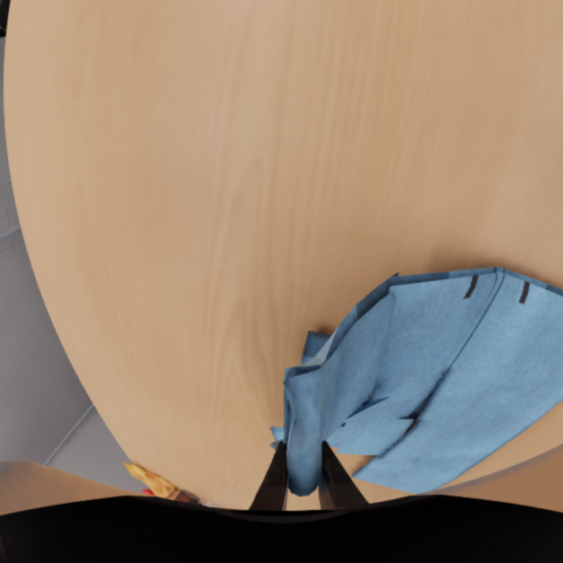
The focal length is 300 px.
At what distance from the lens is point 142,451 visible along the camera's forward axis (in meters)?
0.613

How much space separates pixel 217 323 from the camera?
0.262m

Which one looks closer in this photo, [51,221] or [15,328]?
[51,221]

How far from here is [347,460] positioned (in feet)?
1.046

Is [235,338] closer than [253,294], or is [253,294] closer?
[253,294]

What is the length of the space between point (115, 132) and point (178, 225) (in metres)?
0.098

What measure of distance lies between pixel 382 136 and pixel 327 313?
0.129 metres

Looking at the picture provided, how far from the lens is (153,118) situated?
0.593 feet

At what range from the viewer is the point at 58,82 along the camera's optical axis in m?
0.184

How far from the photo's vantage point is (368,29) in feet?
0.380

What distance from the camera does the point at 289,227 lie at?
0.193 m

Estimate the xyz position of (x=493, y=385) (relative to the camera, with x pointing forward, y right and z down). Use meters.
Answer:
(0.189, 0.171, 0.084)

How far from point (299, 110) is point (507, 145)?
12.2 centimetres

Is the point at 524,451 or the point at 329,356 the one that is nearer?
the point at 329,356

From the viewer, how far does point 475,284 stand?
14.5cm

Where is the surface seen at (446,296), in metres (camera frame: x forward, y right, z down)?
(0.145, 0.089, 0.008)

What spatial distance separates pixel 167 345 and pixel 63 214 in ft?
0.629

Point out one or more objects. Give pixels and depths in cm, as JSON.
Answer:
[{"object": "trousers", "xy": [406, 332], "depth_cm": 15.5}]
